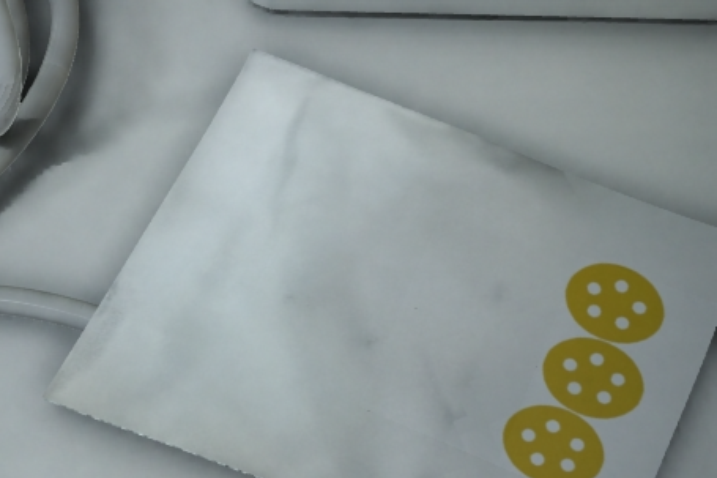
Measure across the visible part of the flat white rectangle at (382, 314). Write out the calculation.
True size ≈ 15.0 cm
Edge pixels: (149, 222), (674, 429)
Apparent size = sqrt((674 - 149)^2 + (429 - 222)^2) = 564 px
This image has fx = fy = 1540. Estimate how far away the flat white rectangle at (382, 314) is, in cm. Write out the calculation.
Depth = focal length * true size / apparent size = 1540 * 15.0 / 564 = 41.0 cm
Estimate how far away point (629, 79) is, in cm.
44.1
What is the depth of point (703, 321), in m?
0.398
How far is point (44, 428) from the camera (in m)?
0.417
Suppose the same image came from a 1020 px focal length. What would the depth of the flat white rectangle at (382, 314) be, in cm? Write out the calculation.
Depth = focal length * true size / apparent size = 1020 * 15.0 / 564 = 27.1 cm
